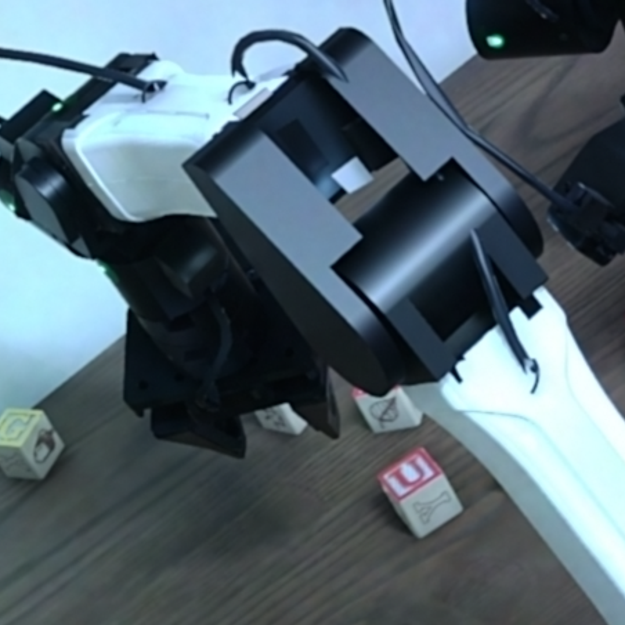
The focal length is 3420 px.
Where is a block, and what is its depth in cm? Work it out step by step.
Location: (15, 454)
Edges: (4, 412), (45, 474)
Size in the image = sqrt((45 - 4)^2 + (474 - 412)^2) = 74 px
Actual size ≈ 4.7 cm
Distance = focal length * actual size / size in the image = 3420 * 4.7 / 74 = 217.2 cm
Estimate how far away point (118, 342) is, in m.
2.146
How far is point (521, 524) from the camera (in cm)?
185.9
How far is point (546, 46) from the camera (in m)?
1.713
